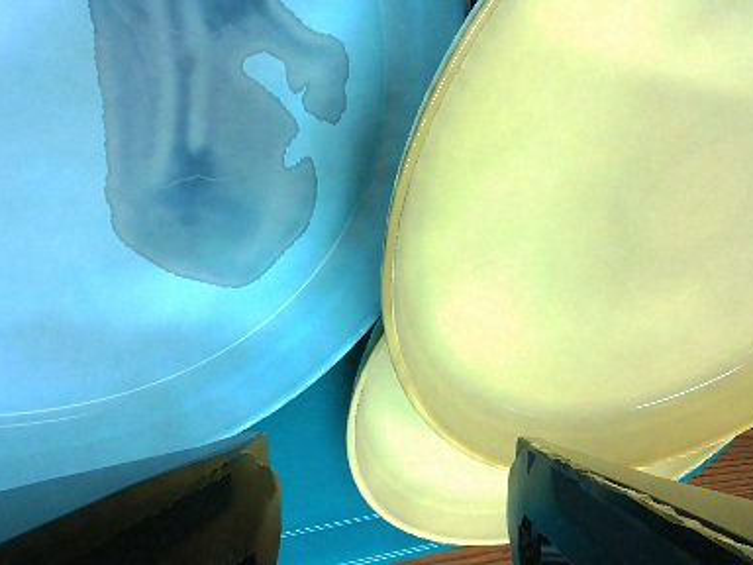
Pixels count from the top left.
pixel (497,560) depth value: 0.31 m.
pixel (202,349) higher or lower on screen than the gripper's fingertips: Higher.
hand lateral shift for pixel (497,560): 0.05 m right.
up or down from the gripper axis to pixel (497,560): Down.
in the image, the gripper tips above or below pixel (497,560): Above.
